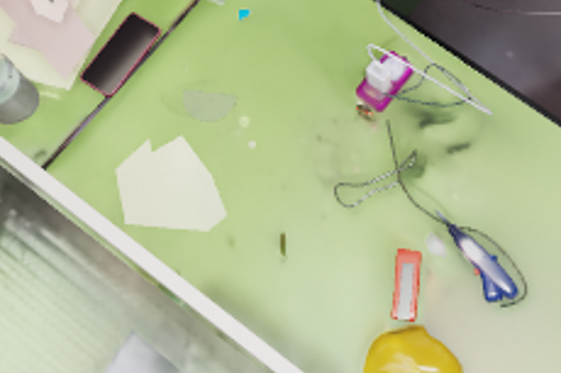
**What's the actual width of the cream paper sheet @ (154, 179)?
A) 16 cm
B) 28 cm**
A)

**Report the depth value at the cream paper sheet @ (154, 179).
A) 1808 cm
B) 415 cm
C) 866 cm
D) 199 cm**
D)

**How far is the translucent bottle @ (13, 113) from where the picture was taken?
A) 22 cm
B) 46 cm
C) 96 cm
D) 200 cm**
D)

